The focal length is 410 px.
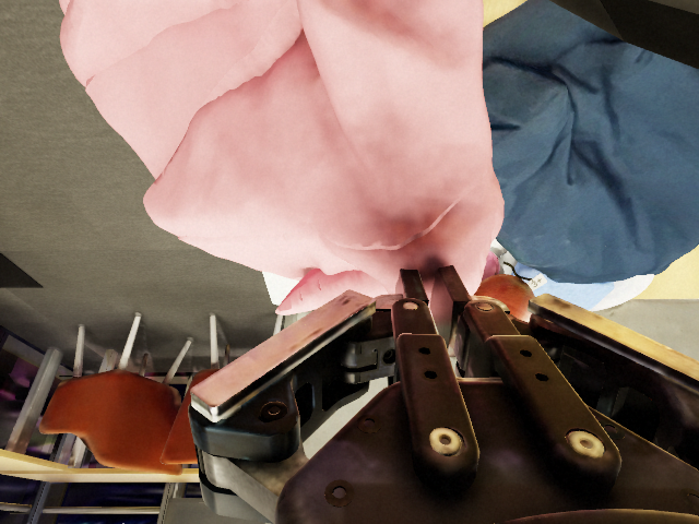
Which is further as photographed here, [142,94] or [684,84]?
[684,84]

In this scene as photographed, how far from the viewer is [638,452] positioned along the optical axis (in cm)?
8.2

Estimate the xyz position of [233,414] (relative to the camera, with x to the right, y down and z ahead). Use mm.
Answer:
(-24, 31, 85)

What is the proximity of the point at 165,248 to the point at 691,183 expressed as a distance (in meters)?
1.798

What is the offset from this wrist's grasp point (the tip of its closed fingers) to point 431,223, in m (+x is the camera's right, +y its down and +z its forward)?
(0.001, -0.024, -0.014)

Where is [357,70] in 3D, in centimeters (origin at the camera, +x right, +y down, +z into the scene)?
(0.3, -6.1, 13.1)

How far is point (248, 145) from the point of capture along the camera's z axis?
7.19 inches

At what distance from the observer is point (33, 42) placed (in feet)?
3.399

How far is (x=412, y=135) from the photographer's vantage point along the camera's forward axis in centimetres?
14.8

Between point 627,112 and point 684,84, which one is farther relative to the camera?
point 627,112

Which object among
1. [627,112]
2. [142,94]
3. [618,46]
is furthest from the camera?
[627,112]

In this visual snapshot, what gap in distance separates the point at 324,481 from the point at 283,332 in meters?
0.041

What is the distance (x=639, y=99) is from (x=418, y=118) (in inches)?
9.92

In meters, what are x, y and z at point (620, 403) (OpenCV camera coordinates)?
(0.074, 0.038, 0.112)

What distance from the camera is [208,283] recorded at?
6.619ft

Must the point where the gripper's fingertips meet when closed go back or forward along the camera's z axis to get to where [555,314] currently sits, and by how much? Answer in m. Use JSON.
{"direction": "back", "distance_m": 0.056}

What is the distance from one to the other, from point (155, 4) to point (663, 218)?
1.355 feet

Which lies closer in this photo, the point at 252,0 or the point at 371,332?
the point at 371,332

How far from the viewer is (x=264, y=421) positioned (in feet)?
0.279

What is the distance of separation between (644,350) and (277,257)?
16.3 centimetres

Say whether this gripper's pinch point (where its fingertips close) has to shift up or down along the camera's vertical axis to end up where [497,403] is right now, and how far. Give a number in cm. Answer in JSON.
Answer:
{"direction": "down", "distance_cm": 2.3}

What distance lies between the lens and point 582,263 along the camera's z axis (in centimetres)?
40.4

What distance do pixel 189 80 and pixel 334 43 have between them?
10.4 cm

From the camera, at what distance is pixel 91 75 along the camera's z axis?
0.238m

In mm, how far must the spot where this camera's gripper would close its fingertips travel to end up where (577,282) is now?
369

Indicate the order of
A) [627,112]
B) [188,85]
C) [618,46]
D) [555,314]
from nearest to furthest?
[555,314] → [188,85] → [618,46] → [627,112]

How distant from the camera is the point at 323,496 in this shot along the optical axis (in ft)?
0.235
